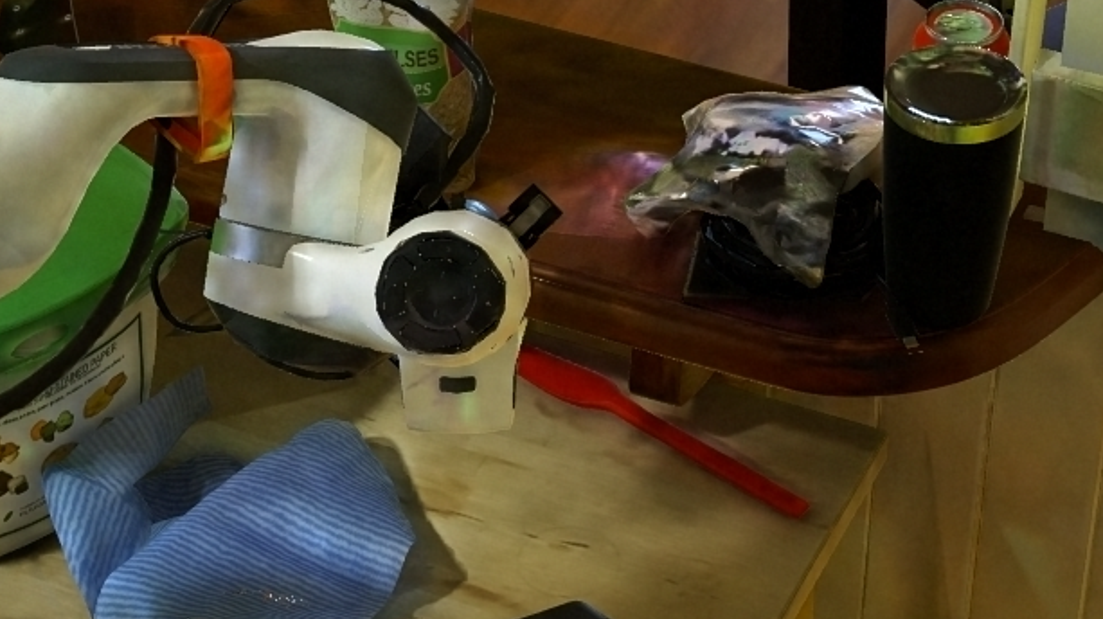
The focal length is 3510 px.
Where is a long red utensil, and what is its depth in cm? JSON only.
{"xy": [582, 385], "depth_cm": 245.8}
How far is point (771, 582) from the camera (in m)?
2.313
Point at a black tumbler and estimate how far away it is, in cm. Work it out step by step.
Pixel: (932, 263)
Edges: (881, 204), (1009, 216)
Span in pixels = √((1009 − 881)² + (216 − 204)²) = 129 px
Real span ≈ 8.1 cm
Distance = focal length × real span / span in pixels = 3510 × 8.1 / 129 = 220.4 cm
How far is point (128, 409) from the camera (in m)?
2.341
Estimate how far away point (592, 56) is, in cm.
252.5
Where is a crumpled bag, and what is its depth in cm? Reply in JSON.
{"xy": [771, 171], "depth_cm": 228.6}
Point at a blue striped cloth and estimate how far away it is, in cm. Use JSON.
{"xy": [310, 537], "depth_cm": 228.3}
